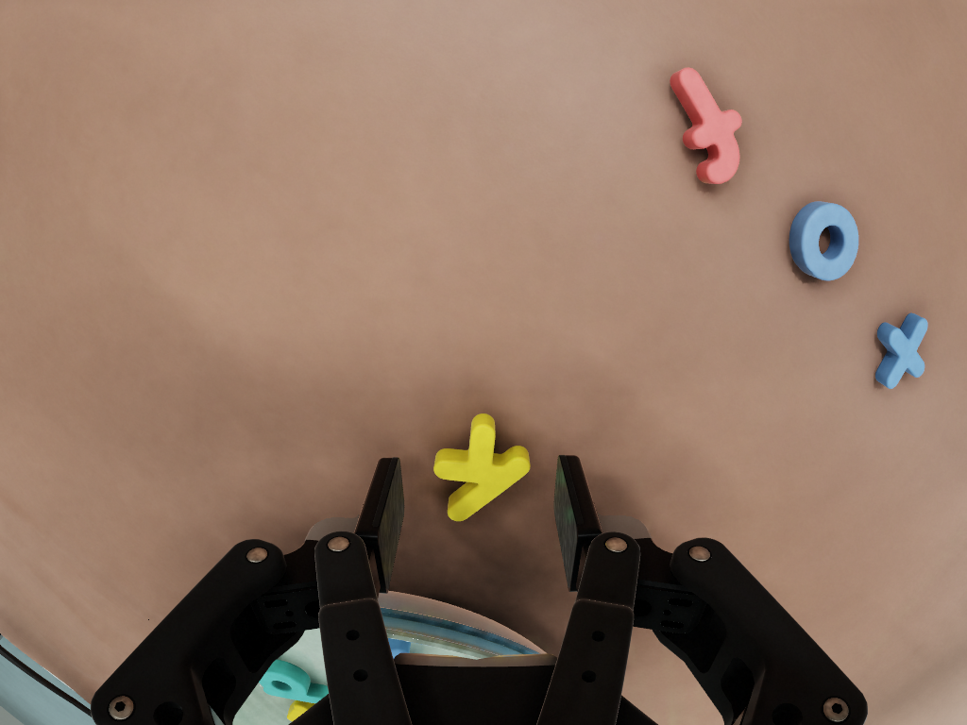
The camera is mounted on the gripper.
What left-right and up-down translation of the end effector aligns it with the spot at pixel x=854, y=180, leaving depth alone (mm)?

right 128 millimetres, up 100 millimetres

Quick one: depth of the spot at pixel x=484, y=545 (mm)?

180 millimetres

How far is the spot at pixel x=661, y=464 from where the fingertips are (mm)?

67 millimetres

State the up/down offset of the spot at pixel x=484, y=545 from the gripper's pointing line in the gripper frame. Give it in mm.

down 41 millimetres

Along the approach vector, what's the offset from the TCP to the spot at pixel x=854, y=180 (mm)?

14 millimetres

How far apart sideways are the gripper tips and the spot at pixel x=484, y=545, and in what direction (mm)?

right 2 millimetres

